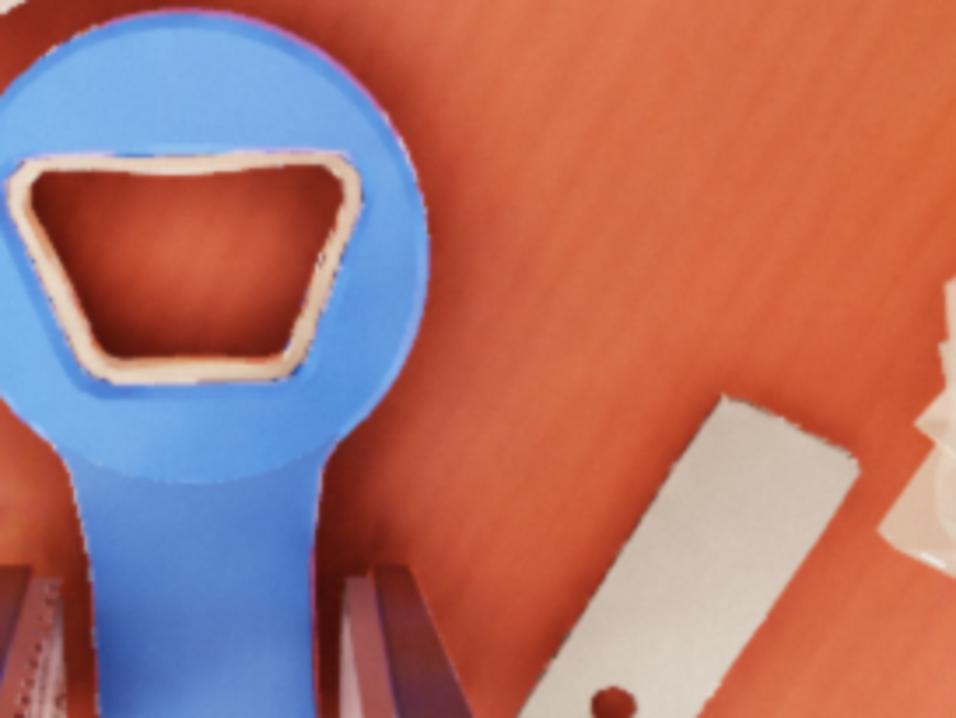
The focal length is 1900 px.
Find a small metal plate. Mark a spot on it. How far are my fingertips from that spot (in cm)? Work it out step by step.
Where the fingertips would meet: pixel (202, 669), depth ≈ 21.0 cm
Small metal plate: pixel (733, 467), depth ≈ 20.4 cm
Forward = object depth - fingertip depth = 20.4 - 21.0 = -0.6 cm
Right of the fingertips ≈ 5.7 cm
Down from the fingertips ≈ -2.2 cm
Straight-line distance = √(forward² + right² + down²) = √((-0.6)² + 5.7² + (-2.2)²) = 6.1 cm
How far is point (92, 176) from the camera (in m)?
0.199
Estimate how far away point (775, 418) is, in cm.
20.1
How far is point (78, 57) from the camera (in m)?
0.184
